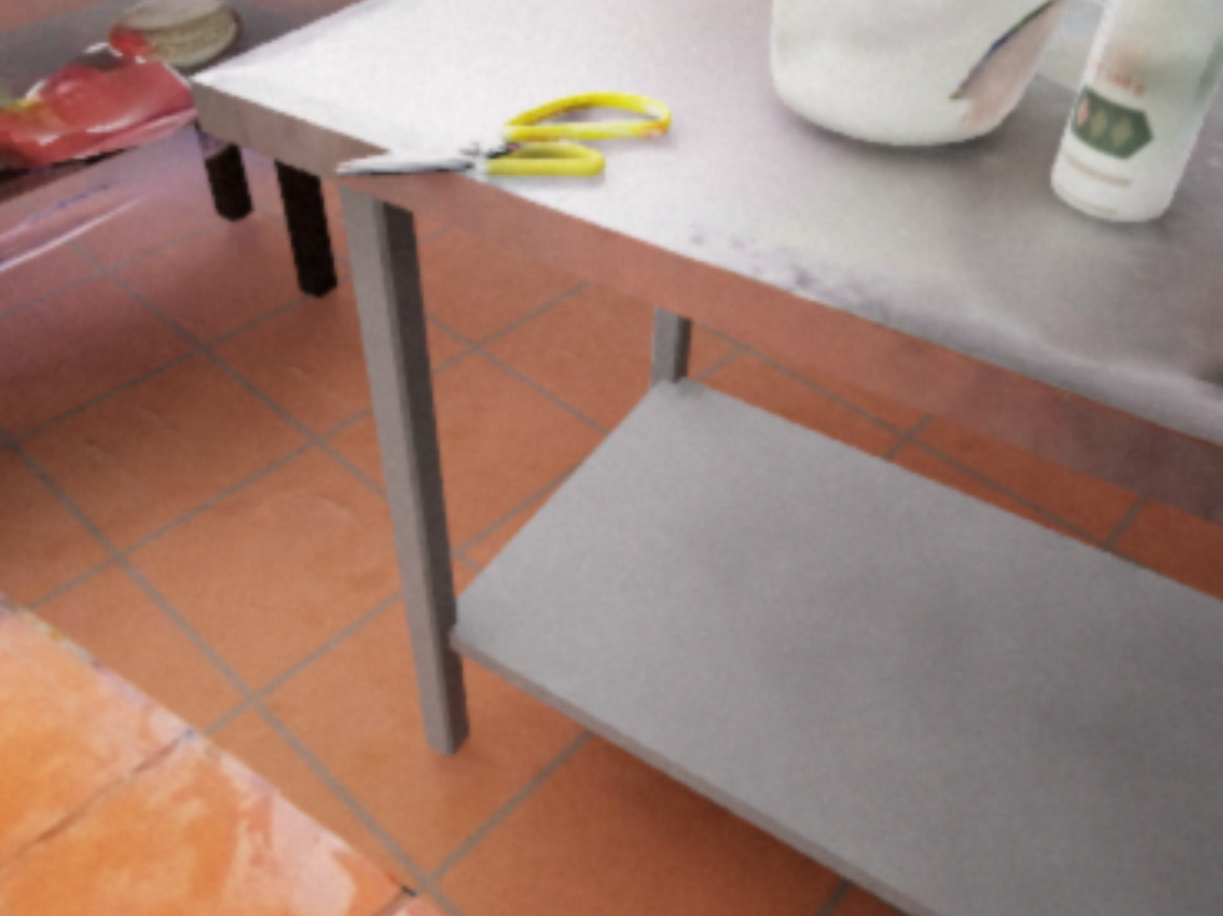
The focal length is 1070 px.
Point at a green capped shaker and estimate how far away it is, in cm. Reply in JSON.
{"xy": [1155, 107], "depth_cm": 50.7}
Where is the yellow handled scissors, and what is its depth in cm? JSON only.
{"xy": [563, 160], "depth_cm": 56.2}
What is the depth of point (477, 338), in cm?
169.9
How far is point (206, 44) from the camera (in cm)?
141.0
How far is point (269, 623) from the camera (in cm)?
127.4
